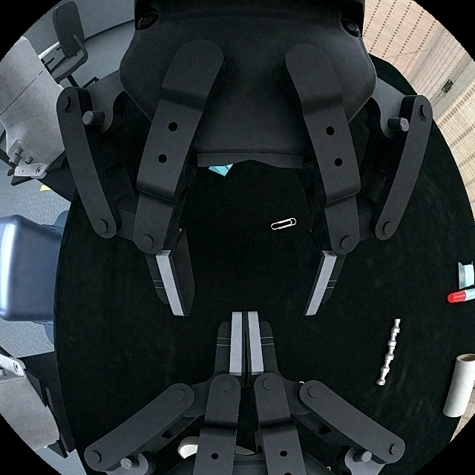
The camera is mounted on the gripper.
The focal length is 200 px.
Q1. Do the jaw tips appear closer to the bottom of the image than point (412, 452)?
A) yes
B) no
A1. B) no

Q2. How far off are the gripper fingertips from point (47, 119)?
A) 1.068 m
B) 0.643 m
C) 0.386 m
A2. C) 0.386 m

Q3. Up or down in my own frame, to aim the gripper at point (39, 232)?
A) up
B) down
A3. B) down

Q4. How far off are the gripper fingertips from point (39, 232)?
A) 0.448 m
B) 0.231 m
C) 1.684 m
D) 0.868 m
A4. A) 0.448 m

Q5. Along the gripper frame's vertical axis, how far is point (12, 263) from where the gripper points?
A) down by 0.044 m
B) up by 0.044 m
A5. A) down by 0.044 m

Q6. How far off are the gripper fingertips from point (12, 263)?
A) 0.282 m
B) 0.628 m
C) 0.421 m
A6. C) 0.421 m

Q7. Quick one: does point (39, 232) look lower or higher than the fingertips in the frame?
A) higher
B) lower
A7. A) higher

